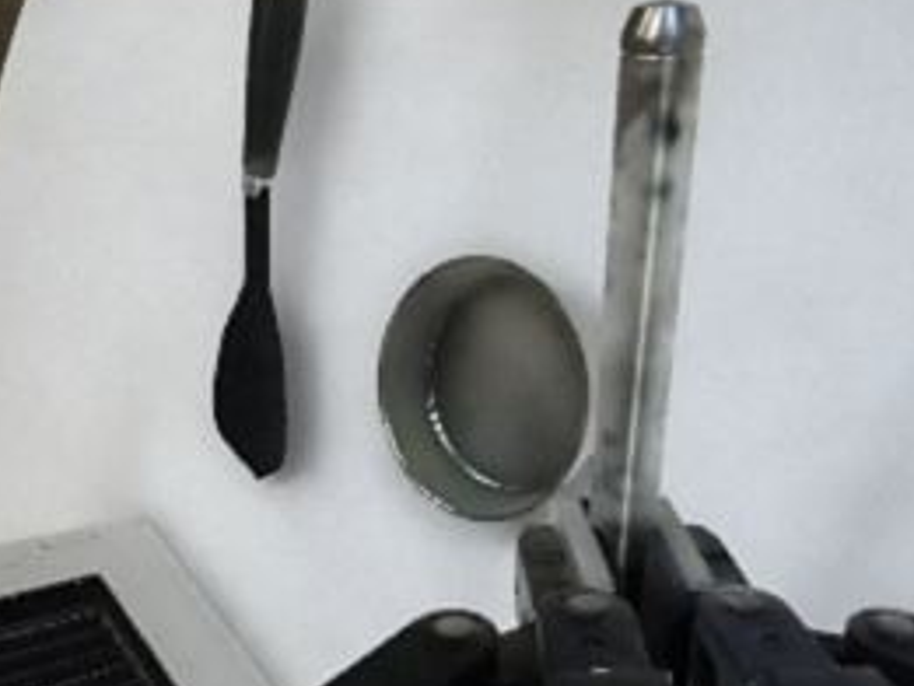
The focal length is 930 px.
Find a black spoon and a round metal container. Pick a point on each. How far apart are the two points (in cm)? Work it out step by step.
Black spoon: pixel (257, 383), depth ≈ 42.4 cm
Round metal container: pixel (492, 449), depth ≈ 35.7 cm
Difference in the image plane ≈ 10.7 cm
Depth difference = 42.4 − 35.7 = 6.7 cm
Distance = √(difference in the image plane² + depth difference²) = √(10.7² + 6.7²) = 12.6 cm
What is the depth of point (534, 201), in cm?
33.3
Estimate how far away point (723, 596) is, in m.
0.13
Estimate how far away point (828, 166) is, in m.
0.27
